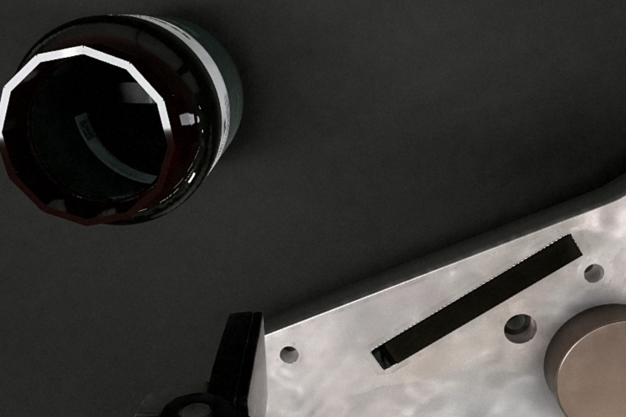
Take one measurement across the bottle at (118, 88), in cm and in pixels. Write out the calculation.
Physical span ≈ 6.1 cm
Opposite edges: (118, 14), (118, 225)
Span in pixels = 225 - 14 = 211 px
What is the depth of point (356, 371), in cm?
31.9
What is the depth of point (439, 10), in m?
0.291
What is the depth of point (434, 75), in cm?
29.9
